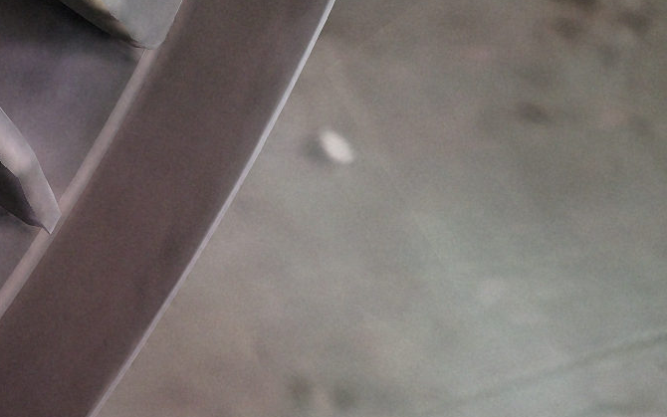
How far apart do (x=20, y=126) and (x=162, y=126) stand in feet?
0.159

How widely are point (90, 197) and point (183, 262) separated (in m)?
0.059

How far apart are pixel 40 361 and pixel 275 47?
0.358 ft

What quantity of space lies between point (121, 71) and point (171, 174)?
48mm

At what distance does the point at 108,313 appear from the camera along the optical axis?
2.326 ft

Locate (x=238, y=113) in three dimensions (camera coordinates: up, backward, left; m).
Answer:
(0.026, -0.727, 0.026)

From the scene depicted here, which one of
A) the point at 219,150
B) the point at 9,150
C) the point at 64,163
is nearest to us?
the point at 9,150

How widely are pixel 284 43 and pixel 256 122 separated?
0.024m

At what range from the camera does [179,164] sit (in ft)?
2.332

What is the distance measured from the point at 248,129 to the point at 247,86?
0.71 inches

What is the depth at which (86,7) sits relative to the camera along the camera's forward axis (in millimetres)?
645

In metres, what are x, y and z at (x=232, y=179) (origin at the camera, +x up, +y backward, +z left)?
(0.008, -0.744, 0.028)

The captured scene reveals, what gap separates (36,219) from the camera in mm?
657

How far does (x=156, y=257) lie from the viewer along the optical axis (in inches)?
28.38

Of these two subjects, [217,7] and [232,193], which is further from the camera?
[232,193]

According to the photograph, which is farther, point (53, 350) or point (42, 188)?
point (53, 350)

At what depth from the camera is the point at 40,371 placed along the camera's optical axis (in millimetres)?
693

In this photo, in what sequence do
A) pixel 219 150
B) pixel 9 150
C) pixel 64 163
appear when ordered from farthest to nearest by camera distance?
1. pixel 219 150
2. pixel 64 163
3. pixel 9 150

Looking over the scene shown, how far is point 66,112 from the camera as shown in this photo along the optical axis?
667 mm

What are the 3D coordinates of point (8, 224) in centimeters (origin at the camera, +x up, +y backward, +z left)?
(-0.4, -66.0, 8.0)

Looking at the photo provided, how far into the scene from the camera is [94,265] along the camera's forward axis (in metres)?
0.697

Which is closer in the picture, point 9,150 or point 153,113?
point 9,150

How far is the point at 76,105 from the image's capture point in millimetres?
668
